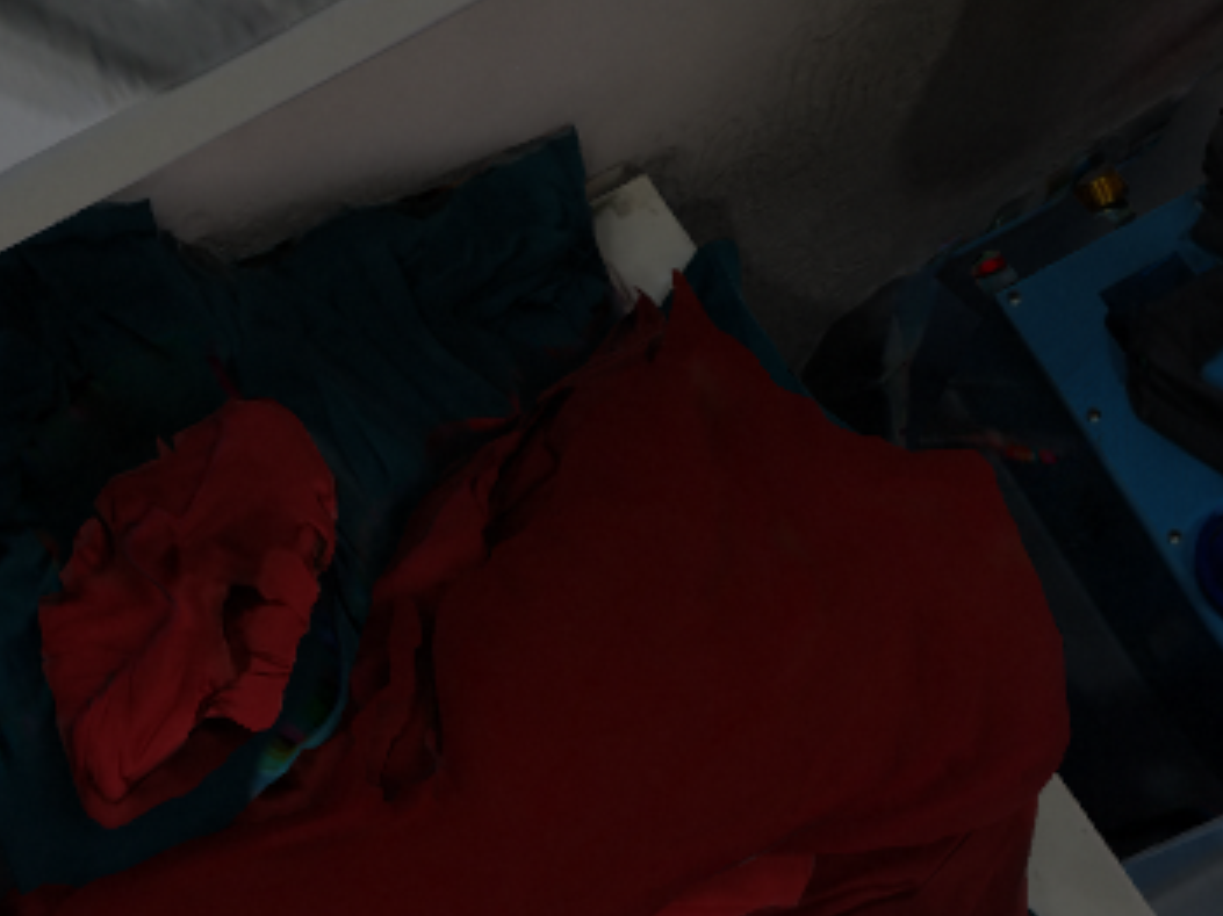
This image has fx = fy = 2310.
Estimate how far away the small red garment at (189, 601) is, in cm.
86.6
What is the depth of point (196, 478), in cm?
84.7
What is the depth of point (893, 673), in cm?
87.5
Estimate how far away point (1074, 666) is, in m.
1.555
